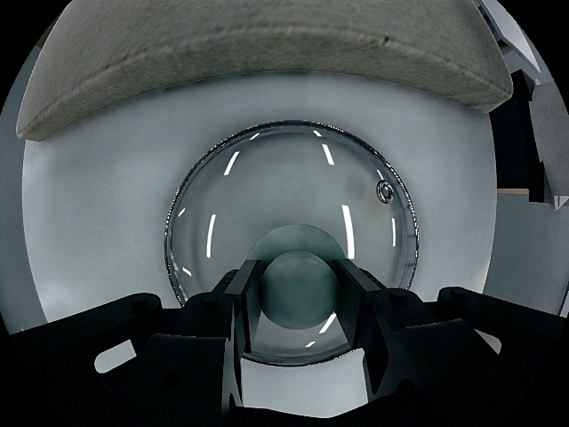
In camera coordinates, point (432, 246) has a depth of 13 cm.
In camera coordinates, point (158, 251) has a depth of 13 cm.
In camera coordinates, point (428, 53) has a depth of 7 cm.
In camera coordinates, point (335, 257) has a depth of 9 cm.
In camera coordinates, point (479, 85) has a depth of 8 cm.
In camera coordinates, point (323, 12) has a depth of 7 cm.
